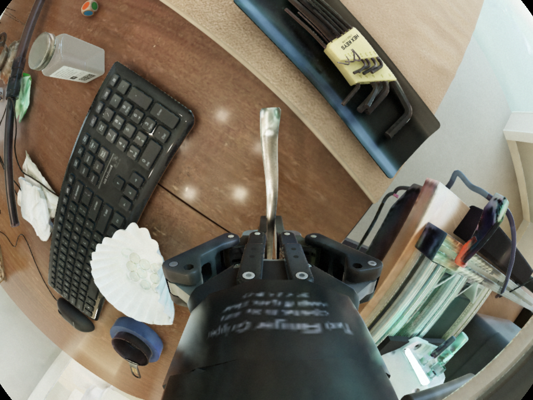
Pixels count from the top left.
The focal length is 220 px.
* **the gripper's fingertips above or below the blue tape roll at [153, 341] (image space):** Above
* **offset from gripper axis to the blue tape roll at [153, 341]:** Left 8.2 inches and down 9.9 inches
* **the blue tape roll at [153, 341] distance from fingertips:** 12.9 inches
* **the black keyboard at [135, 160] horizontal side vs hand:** Left
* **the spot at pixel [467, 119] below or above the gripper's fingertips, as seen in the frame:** Above
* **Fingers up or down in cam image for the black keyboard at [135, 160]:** Up
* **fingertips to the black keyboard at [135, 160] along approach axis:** 1.8 inches
